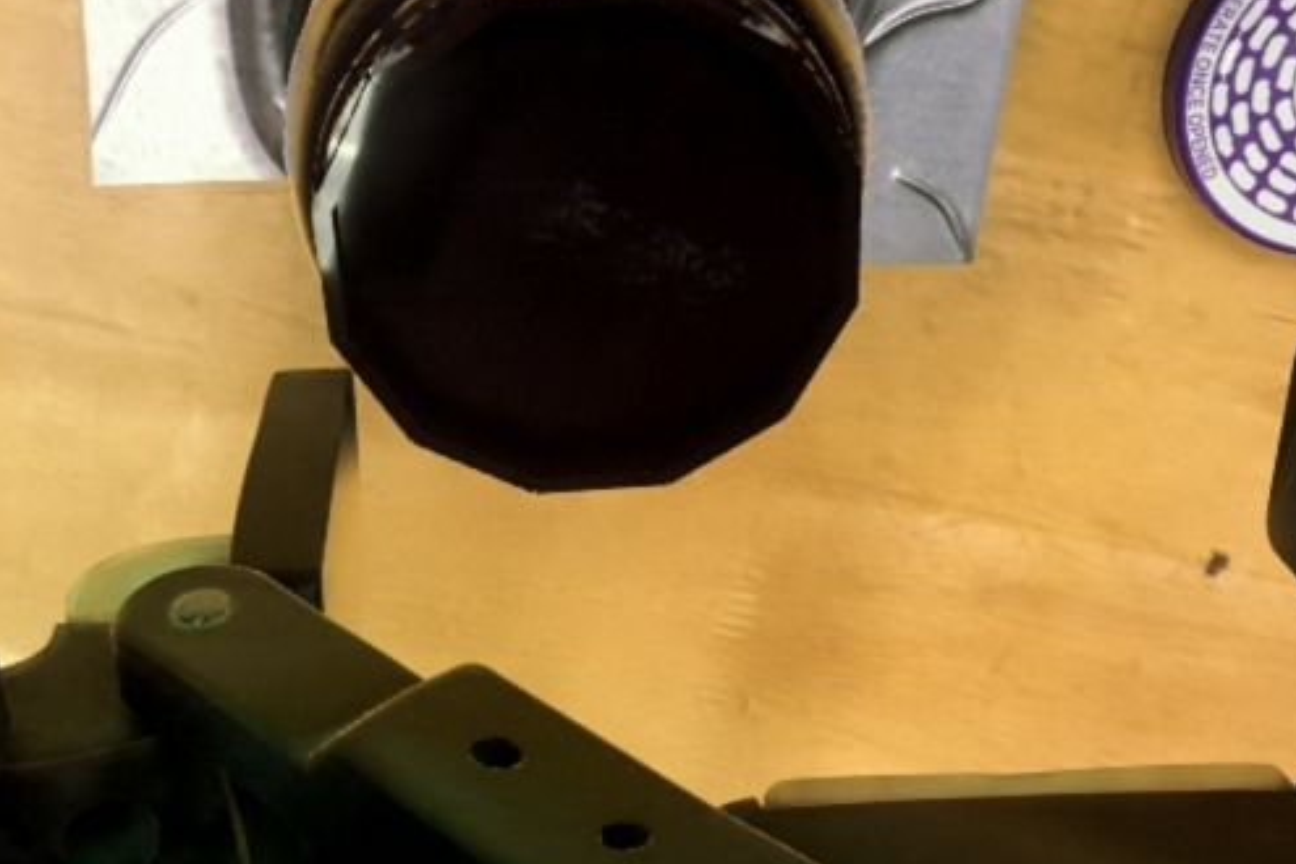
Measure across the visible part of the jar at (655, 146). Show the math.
Actual span ≈ 6.6 cm
Endpoints: (282, 146), (868, 146)
Span in pixels = 868 − 282 = 586 px
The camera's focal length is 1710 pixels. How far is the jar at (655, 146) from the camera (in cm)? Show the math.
Depth = focal length × actual span ÷ span in pixels = 1710 × 6.6 ÷ 586 = 19.3 cm
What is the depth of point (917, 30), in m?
0.30
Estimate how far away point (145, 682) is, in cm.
10.7
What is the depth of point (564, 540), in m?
0.35
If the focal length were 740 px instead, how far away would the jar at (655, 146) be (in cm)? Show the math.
Depth = focal length × actual span ÷ span in pixels = 740 × 6.6 ÷ 586 = 8.3 cm
